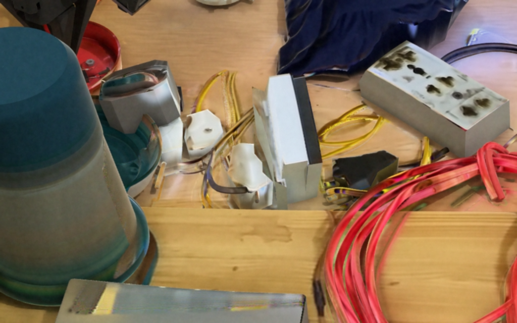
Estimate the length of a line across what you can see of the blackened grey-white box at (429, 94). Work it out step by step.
Physical span ≈ 11.1 cm
Edge pixels: (376, 61), (497, 136)
Span in pixels = √((497 − 376)² + (136 − 61)²) = 142 px
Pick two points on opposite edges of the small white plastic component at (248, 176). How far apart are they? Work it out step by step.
Physical span ≈ 2.7 cm
Edge pixels: (228, 179), (265, 174)
Span in pixels = √((265 − 228)² + (179 − 174)²) = 37 px
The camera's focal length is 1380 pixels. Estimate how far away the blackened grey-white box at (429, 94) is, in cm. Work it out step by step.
Depth = focal length × physical span / span in pixels = 1380 × 11.1 / 142 = 107.9 cm
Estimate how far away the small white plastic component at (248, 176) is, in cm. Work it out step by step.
Depth = focal length × physical span / span in pixels = 1380 × 2.7 / 37 = 100.7 cm
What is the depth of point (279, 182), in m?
0.979
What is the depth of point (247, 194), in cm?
98.9
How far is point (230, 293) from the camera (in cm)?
85.9
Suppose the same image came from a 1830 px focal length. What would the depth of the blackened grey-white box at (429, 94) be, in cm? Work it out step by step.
Depth = focal length × physical span / span in pixels = 1830 × 11.1 / 142 = 143.0 cm
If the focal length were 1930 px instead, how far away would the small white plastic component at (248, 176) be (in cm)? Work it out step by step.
Depth = focal length × physical span / span in pixels = 1930 × 2.7 / 37 = 140.8 cm
